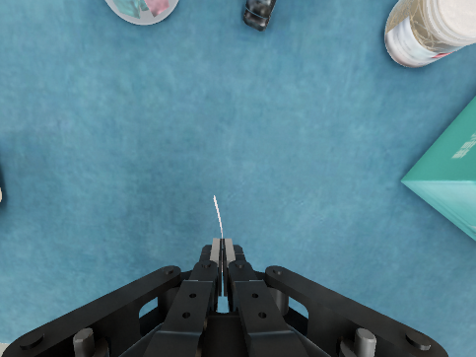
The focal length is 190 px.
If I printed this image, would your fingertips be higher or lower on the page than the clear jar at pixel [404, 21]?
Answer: lower
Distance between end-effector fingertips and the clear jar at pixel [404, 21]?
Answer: around 307 mm
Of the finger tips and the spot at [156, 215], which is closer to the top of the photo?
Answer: the spot at [156, 215]
